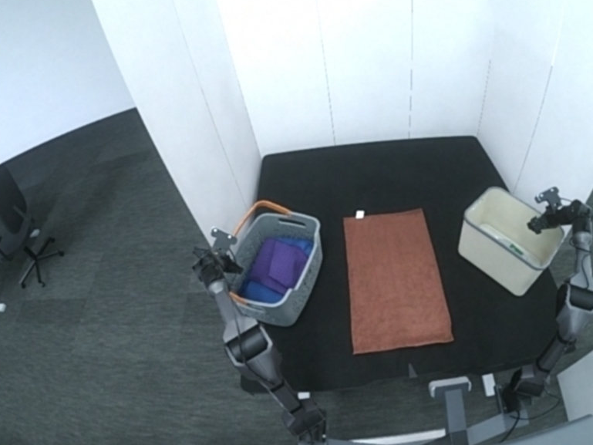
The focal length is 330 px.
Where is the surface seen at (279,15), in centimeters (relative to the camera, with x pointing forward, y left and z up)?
(127.1, 9.2, 90.4)

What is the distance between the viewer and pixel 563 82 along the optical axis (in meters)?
0.868

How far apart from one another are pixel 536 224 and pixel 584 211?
184mm

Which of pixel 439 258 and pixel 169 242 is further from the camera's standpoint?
pixel 169 242

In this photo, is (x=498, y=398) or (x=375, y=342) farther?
(x=375, y=342)

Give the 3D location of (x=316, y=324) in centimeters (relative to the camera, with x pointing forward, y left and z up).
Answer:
(110.3, -6.6, -34.8)

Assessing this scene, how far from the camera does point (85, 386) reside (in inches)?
72.02

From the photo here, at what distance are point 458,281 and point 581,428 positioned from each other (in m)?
1.005

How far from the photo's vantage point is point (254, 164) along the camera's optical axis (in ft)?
5.688

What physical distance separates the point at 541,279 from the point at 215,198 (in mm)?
1271

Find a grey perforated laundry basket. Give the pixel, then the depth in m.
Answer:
(277,313), 1.018 m

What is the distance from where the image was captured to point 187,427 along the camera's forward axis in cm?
157.9

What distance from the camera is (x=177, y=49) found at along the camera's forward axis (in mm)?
908

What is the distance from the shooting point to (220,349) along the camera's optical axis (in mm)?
1885

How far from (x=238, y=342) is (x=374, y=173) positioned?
115.3 cm

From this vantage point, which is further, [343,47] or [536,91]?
[343,47]

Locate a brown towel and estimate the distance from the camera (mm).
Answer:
[401, 311], 1068 mm

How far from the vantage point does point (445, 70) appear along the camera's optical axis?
1.411 meters

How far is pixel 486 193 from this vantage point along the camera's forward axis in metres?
1.105
